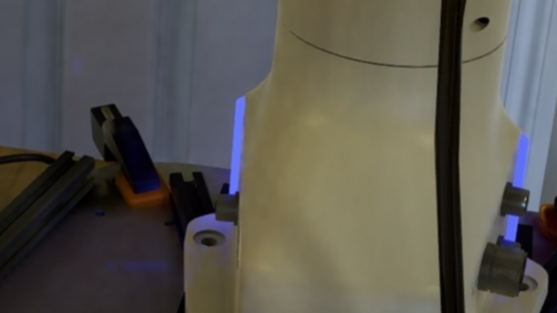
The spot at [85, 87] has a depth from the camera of 192.2 centimeters.
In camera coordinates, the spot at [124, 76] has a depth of 190.8 centimeters.
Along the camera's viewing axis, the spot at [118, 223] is 99.2 centimeters out.
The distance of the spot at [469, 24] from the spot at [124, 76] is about 113.8 centimeters.
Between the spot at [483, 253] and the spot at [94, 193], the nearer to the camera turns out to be the spot at [483, 253].
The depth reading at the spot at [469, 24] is 79.9 centimeters.
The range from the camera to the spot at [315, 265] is 78.2 centimeters.
